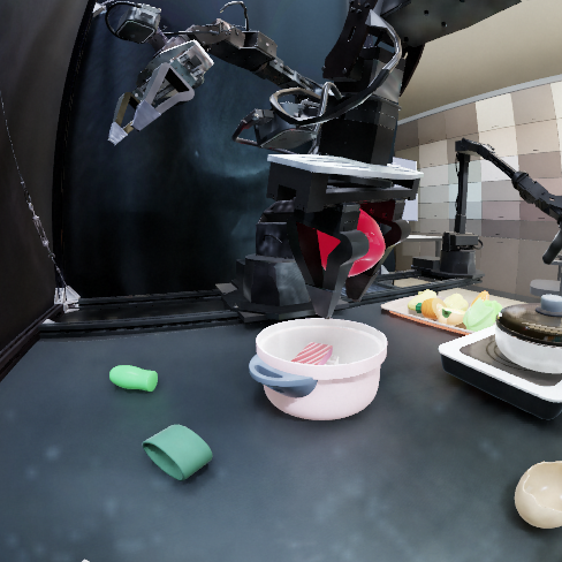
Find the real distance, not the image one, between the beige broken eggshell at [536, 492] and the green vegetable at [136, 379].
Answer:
33.1 cm.
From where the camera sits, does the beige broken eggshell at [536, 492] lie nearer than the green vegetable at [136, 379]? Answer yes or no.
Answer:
Yes.
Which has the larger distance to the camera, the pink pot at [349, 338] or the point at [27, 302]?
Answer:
The point at [27, 302].
